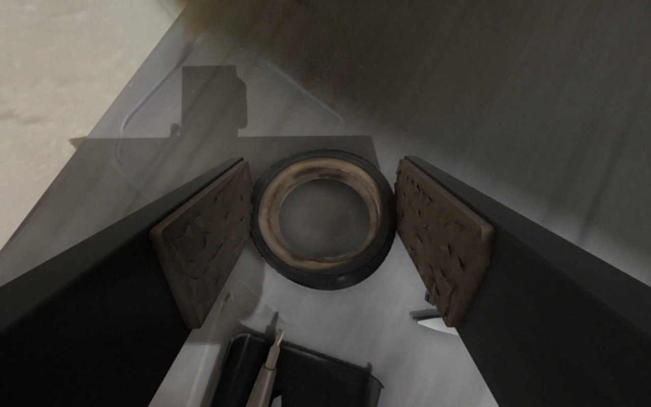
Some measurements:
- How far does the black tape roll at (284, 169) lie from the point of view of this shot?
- approx. 79 millimeters
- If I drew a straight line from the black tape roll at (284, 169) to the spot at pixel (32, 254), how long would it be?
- approx. 137 millimeters
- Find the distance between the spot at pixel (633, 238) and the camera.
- approx. 106 millimeters
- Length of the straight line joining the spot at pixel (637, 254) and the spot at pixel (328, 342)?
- approx. 152 millimeters
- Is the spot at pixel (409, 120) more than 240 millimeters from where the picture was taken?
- nope
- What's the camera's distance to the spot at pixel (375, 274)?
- approx. 105 millimeters
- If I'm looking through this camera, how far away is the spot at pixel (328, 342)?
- approx. 100 millimeters
